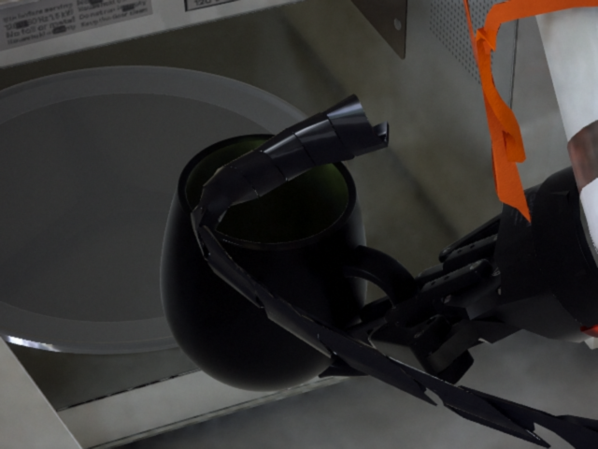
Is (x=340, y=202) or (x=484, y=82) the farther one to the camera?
(x=340, y=202)

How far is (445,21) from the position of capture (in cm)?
111.4

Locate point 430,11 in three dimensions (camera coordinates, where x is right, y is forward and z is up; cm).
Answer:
(7.5, 112.9, 12.1)

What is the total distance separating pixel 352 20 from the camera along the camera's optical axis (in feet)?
4.082

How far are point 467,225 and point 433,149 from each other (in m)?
0.053

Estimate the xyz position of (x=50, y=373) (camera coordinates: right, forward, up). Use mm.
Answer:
(-134, 1079, -81)

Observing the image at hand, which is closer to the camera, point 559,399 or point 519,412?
point 519,412

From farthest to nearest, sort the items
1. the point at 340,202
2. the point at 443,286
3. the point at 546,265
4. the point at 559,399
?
the point at 559,399
the point at 340,202
the point at 443,286
the point at 546,265

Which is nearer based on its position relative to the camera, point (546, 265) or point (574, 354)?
point (546, 265)

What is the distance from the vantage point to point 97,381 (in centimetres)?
107.4

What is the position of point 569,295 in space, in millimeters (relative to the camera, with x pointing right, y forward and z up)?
(117, 858, -30)

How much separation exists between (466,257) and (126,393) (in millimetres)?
228

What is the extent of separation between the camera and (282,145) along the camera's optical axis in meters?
0.798

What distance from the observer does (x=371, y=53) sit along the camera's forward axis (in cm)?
122.9

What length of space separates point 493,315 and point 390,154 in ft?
1.173

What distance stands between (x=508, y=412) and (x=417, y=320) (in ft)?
0.895

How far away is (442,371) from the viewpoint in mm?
887

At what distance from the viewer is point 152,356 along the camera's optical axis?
1090mm

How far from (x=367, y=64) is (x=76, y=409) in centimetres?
31.1

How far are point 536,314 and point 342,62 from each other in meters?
0.435

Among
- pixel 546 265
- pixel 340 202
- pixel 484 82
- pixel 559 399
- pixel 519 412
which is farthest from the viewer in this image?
pixel 559 399

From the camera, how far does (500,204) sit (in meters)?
1.105

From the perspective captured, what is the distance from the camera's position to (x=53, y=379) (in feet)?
3.527
